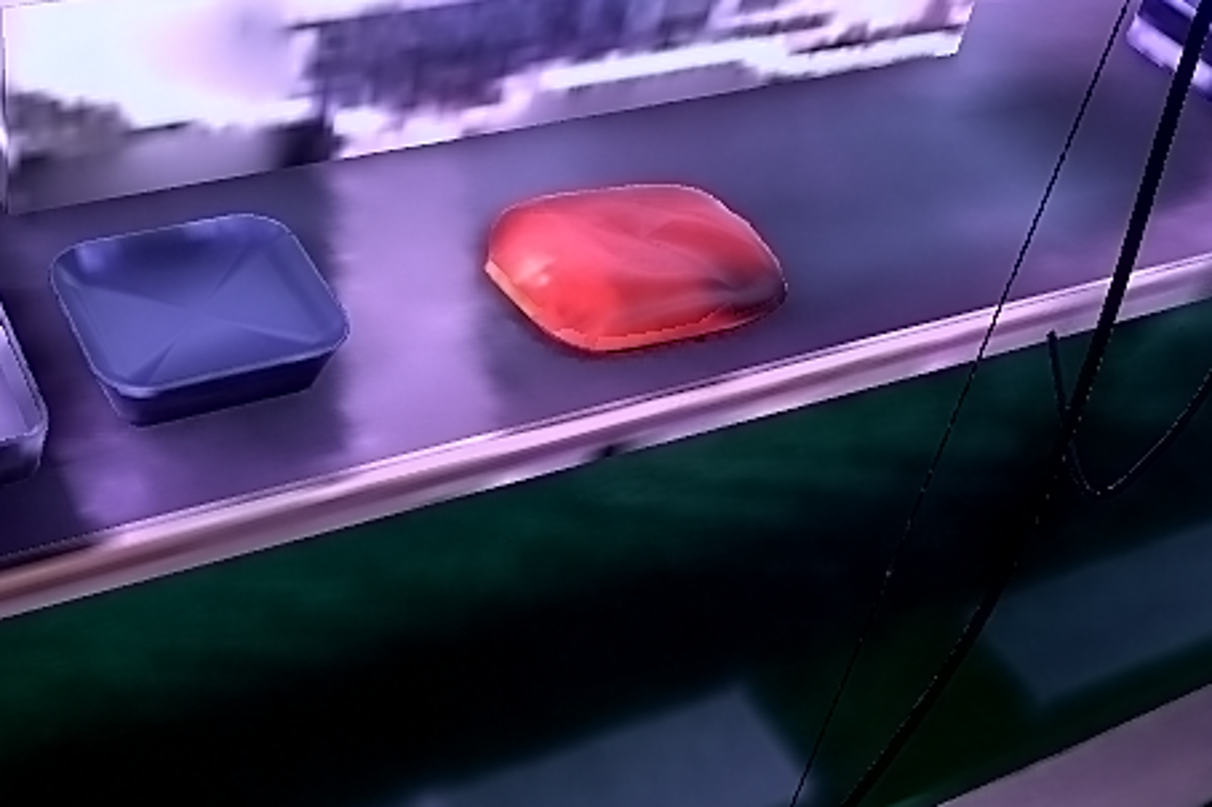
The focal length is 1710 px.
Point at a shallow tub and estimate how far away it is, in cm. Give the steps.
Location: (281, 321)
Opposite edges: (77, 343), (328, 285)
Size in the image = sqrt((328 - 77)^2 + (343 - 285)^2) = 258 px
Physical size: about 10.0 cm
Distance from the camera = focal length * physical size / size in the image = 1710 * 10.0 / 258 = 66.3 cm
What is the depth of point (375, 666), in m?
1.195
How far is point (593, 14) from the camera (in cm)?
79.5
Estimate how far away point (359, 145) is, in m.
0.779
